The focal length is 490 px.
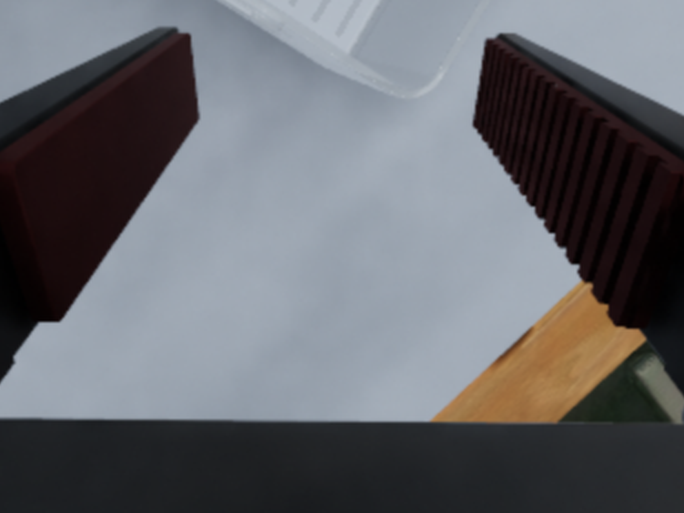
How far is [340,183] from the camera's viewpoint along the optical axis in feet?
0.65

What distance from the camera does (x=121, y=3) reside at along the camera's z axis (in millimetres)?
152

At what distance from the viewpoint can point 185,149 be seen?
17.9 cm

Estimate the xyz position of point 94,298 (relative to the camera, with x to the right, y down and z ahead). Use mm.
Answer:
(-97, 12, 196)

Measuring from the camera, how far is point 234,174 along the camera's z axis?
0.19 m

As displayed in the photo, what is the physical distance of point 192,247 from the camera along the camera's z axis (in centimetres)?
19.6

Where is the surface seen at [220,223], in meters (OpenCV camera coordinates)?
(-0.049, -0.017, 0.195)

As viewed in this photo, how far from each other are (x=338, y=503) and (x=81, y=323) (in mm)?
205

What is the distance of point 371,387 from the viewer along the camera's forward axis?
24.8 centimetres

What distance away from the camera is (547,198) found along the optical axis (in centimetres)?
8.0

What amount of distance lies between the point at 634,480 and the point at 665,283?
43mm

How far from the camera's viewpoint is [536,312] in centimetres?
25.3

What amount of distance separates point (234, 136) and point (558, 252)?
6.38 inches

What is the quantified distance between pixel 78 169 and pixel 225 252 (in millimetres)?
141

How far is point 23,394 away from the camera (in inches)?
8.13

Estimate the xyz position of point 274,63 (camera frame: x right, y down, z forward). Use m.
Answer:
(-0.026, -0.075, 0.172)
